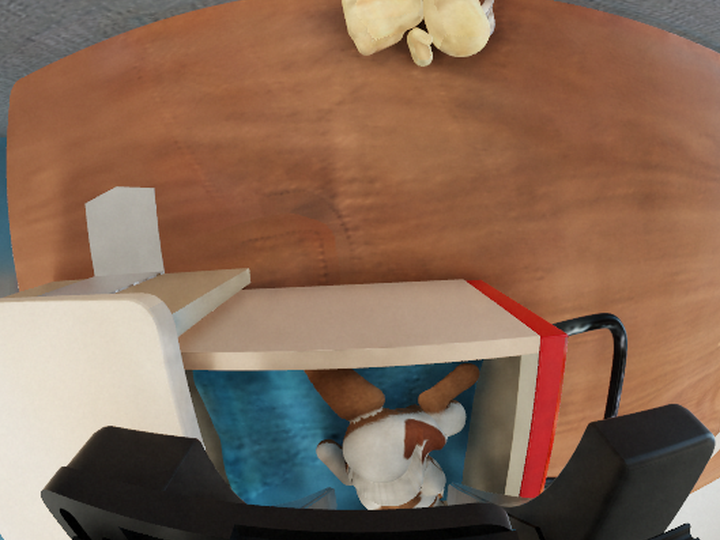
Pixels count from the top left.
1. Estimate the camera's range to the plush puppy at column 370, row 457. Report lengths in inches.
4.6 in
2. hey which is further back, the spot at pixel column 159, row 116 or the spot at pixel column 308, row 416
the spot at pixel column 159, row 116
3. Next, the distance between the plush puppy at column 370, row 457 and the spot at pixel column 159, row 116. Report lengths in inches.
7.3 in
